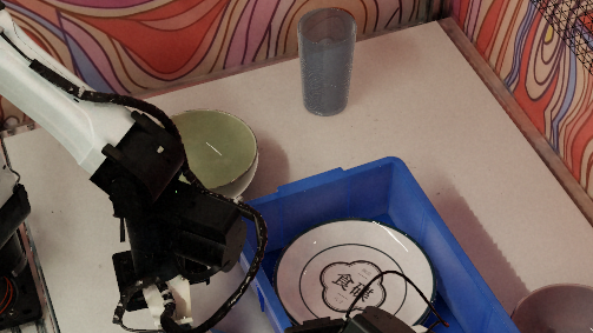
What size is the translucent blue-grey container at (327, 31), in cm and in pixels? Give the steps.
Actual size ≈ 15.4 cm
Edge pixels: (327, 8), (327, 116)
Size in the image = 116 − 8 = 108 px
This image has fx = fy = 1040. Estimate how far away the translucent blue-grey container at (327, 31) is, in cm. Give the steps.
Depth = focal length × actual size / size in the image = 1040 × 15.4 / 108 = 148.3 cm
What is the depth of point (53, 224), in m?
1.397
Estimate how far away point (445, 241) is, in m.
1.238
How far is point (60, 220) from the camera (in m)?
1.400
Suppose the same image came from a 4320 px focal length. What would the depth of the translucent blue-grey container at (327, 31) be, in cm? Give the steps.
Depth = focal length × actual size / size in the image = 4320 × 15.4 / 108 = 616.0 cm
